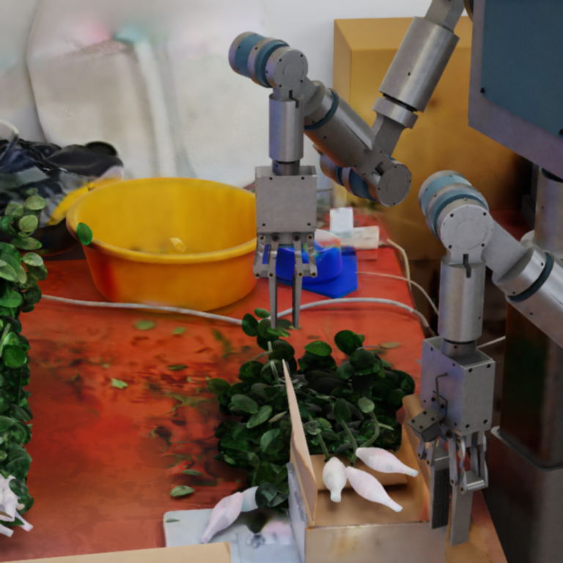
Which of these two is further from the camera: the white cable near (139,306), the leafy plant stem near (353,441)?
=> the white cable
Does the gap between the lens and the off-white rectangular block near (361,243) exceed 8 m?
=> no
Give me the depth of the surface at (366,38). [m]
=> about 3.47 m
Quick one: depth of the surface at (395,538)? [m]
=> about 2.31 m
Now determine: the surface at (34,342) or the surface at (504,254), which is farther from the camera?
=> the surface at (34,342)
